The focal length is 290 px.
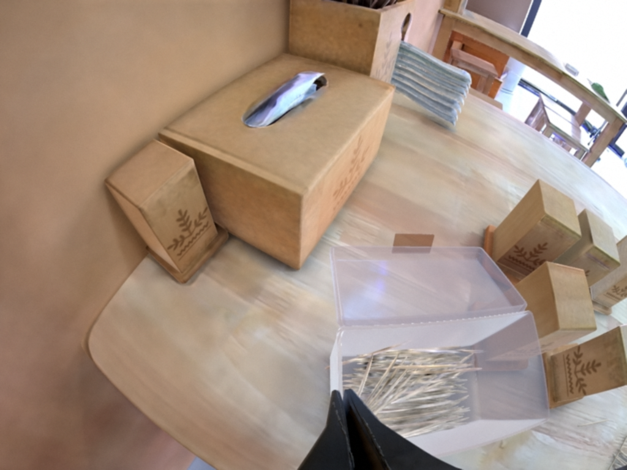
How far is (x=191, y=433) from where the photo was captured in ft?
0.464

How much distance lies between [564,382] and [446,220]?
0.186 meters

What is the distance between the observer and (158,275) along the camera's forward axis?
20.0cm

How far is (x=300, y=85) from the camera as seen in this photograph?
0.624 ft

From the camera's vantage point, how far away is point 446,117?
1.081 ft

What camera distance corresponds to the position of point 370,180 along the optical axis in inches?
10.61

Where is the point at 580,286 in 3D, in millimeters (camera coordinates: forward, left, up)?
(121, -165, -32)

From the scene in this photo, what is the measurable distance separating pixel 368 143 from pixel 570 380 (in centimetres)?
26.0

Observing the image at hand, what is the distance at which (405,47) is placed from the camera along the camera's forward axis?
0.926 feet

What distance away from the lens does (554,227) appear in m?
0.155

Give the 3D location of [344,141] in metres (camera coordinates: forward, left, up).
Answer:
(0.167, -0.019, 0.057)

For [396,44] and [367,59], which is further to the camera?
[396,44]

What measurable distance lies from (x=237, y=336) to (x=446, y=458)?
171 millimetres

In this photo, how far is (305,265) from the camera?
0.215 m

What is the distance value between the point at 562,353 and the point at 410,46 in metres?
0.362

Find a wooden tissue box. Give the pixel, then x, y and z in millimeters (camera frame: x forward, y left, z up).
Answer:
(275, 170), at (149, 20, 34)

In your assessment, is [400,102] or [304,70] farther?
[400,102]

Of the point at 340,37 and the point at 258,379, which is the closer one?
the point at 258,379
